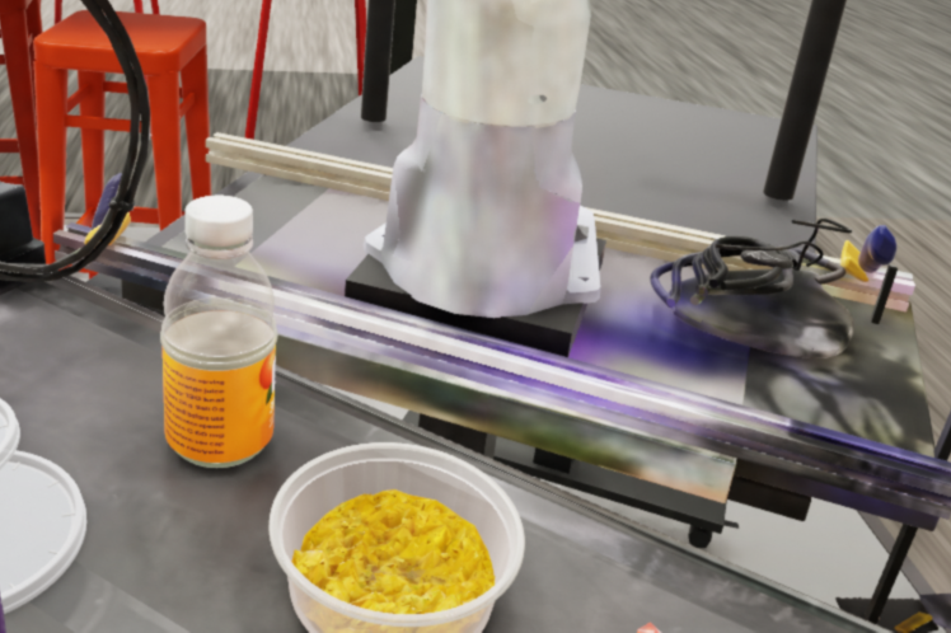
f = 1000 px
I'm curious how wide the clear bottle at (232, 290) is. Roughly is fine. Reply in plain English.

A gripper closing on the clear bottle at (232, 290) needs an opening of about 0.06 m.

Depth of the clear plastic bowl at (321, 613) from the viewer? Roughly is fine. Reply in plain English.

The range from the camera to the clear plastic bowl at (321, 613) is 0.44 m.

Judging from the image, how far is the clear bottle at (232, 290) from the clear plastic bowl at (321, 613)? Roughly is fine. Reply in plain English.

Measured in 3D, the distance from the clear bottle at (232, 290) to the clear plastic bowl at (321, 613) is 0.16 m.

